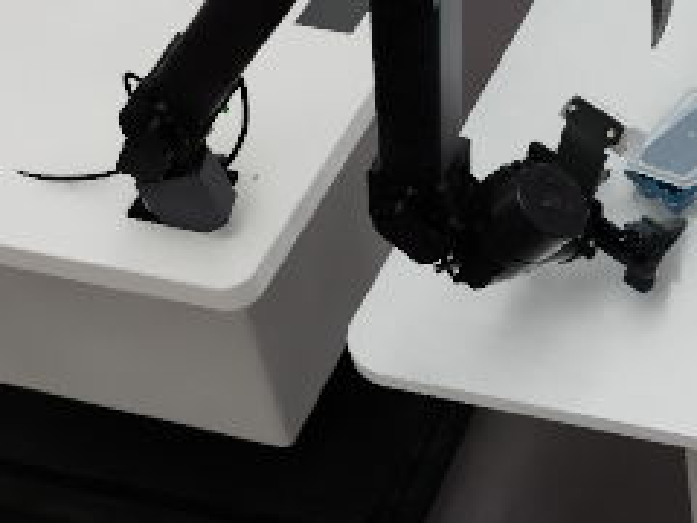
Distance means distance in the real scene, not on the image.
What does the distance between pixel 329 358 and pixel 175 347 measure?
19.5 centimetres

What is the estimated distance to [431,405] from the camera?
183.5 centimetres

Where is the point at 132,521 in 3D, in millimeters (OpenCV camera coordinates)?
(-246, 299, 1850)

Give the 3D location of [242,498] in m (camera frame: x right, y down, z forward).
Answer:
(-0.116, 0.265, 1.782)

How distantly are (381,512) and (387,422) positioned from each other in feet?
0.364

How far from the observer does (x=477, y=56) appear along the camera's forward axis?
8.158 feet

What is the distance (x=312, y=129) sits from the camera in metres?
1.307

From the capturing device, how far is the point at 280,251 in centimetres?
123.2

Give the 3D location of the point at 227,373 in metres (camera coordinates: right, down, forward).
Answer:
(-0.123, 0.116, 1.655)

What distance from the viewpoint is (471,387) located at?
119.4 cm

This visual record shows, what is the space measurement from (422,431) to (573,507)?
0.208 m

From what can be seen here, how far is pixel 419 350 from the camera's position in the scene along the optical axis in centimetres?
123.3

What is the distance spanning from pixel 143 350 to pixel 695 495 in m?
0.602

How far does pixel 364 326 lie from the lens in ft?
4.143

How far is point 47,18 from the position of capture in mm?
1483

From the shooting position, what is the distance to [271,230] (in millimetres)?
1227
